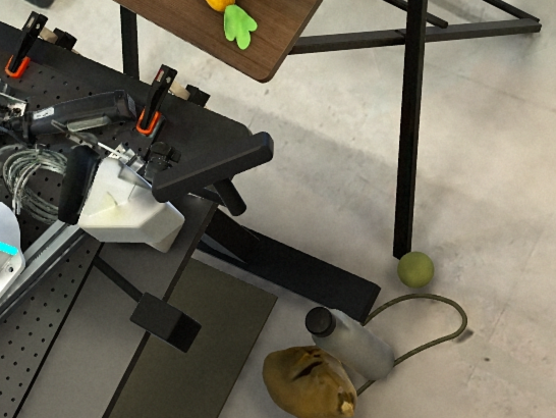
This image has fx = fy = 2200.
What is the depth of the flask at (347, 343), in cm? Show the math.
Actual size: about 7.0 cm
Edges: (337, 359), (360, 325)
Apparent size = sqrt((360 - 337)^2 + (359 - 325)^2) = 41 px
Depth = focal length * actual size / apparent size = 2200 * 7.0 / 41 = 375.6 cm
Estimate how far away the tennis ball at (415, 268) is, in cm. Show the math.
Actual size: about 6.5 cm
Edges: (402, 283), (428, 256)
Apparent size = sqrt((428 - 402)^2 + (283 - 256)^2) = 37 px
Depth = focal length * actual size / apparent size = 2200 * 6.5 / 37 = 386.5 cm
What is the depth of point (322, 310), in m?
3.634
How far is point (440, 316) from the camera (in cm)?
385.3
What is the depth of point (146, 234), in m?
3.209
